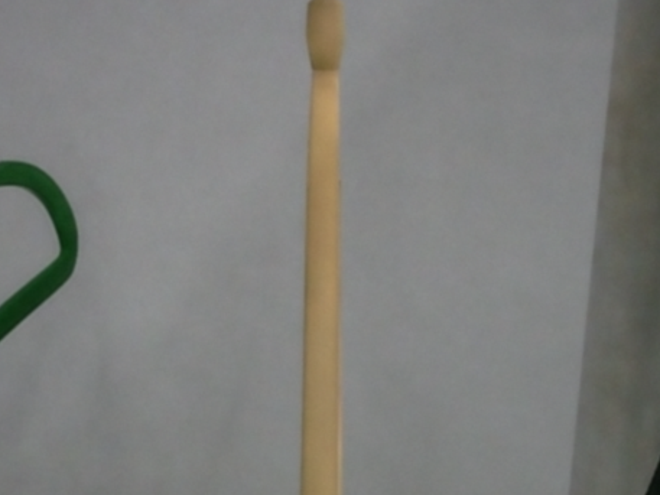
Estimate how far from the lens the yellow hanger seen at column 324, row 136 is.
5.7 inches.
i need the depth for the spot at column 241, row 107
18.4 inches.
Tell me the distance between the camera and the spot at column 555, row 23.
19.1 inches.
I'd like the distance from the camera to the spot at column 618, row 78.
6.2 inches.
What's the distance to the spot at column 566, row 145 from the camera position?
20.1 inches.
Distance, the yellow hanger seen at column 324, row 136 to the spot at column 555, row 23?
14.8 inches.
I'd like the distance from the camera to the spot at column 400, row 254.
20.3 inches.
